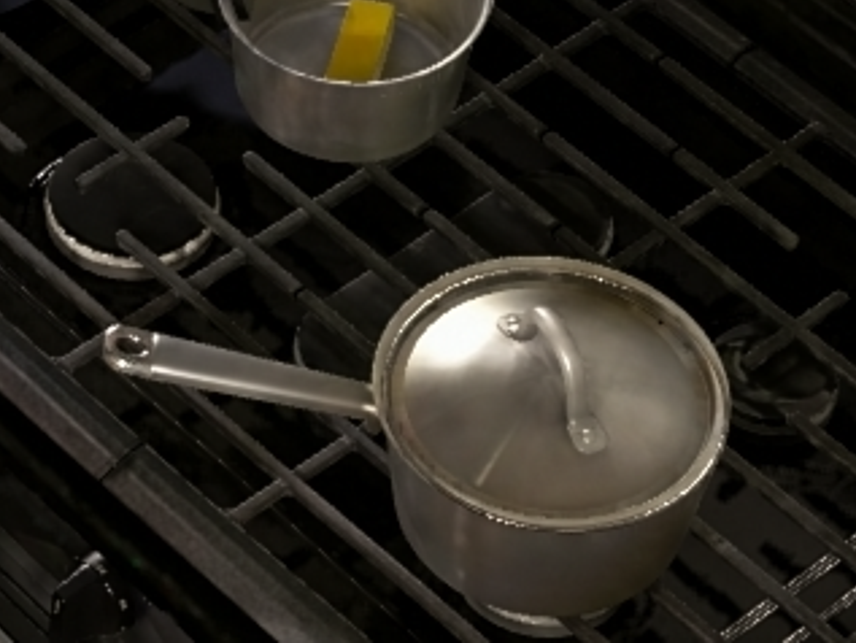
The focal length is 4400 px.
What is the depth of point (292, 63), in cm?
255.8
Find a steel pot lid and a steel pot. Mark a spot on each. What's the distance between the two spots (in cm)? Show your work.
Steel pot lid: at (565, 357), depth: about 236.4 cm
Steel pot: at (614, 568), depth: about 237.4 cm
Offset in the image plane: about 11.8 cm
Depth offset = 237.4 - 236.4 = 1.0 cm
Distance = sqrt(offset in the image plane^2 + depth offset^2) = sqrt(11.8^2 + 1.0^2) = 11.8 cm
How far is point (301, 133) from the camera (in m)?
2.49
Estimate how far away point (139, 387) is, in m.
2.62
